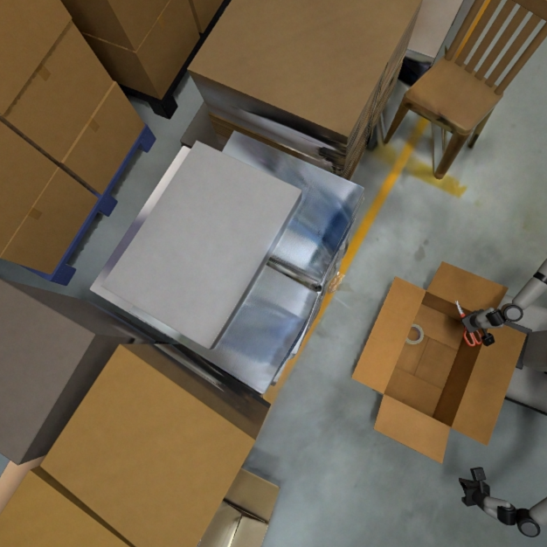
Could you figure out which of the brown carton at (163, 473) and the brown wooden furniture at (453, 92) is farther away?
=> the brown wooden furniture
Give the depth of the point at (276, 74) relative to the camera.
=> around 1.57 m
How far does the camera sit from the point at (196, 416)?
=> around 1.13 m
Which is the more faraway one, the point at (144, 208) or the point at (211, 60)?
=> the point at (144, 208)
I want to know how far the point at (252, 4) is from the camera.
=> around 1.67 m
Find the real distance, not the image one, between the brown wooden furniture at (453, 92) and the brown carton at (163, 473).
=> around 2.10 m
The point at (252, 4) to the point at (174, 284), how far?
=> around 1.35 m
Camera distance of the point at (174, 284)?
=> around 1.42 m
